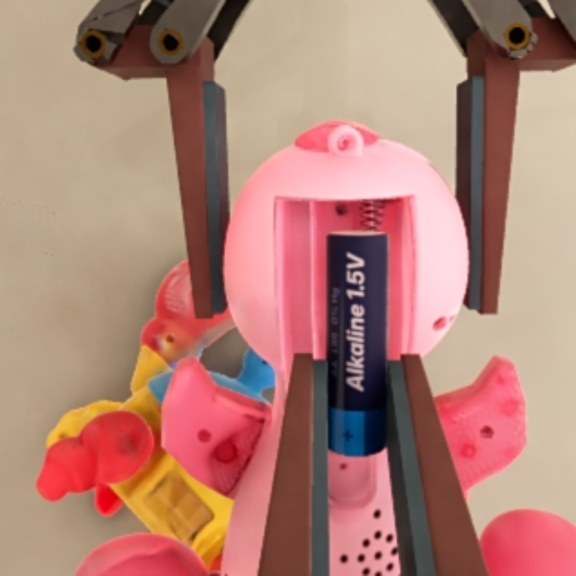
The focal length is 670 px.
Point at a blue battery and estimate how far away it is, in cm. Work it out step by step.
Pixel: (354, 328)
Edges: (357, 230), (357, 458)
Size in pixels = 458 − 230 = 228 px
Actual size ≈ 5.0 cm
Depth = focal length × actual size ÷ size in pixels = 670 × 5.0 ÷ 228 = 14.7 cm
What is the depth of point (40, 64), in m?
0.374
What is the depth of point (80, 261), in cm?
35.9
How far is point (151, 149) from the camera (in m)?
0.367
